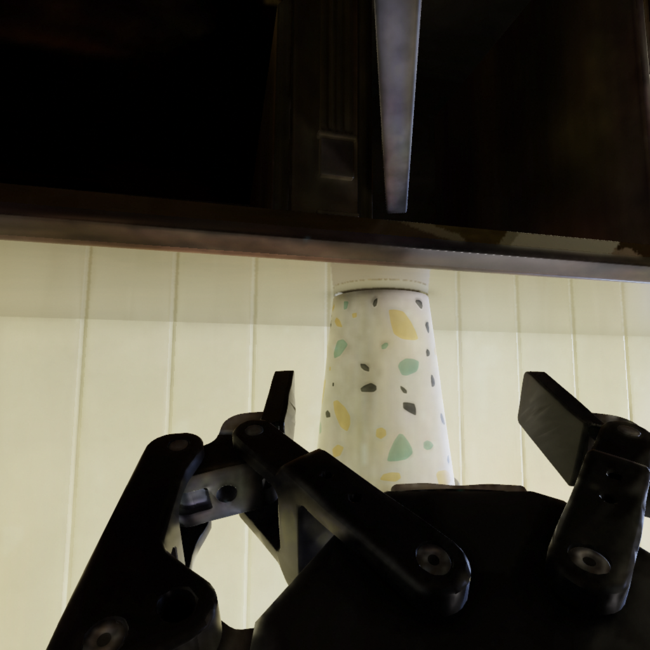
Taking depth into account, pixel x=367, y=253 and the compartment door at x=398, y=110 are 68 millimeters apart.
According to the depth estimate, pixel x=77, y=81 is 241 millimeters from the camera.
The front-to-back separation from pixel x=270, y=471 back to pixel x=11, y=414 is 301 millimeters.
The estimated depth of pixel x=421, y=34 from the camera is 364 millimeters.
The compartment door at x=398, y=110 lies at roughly 116 millimeters from the camera.
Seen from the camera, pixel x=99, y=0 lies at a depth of 188 millimeters.
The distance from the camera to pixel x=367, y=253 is 177 millimeters.
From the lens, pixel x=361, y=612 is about 67 millimeters away.
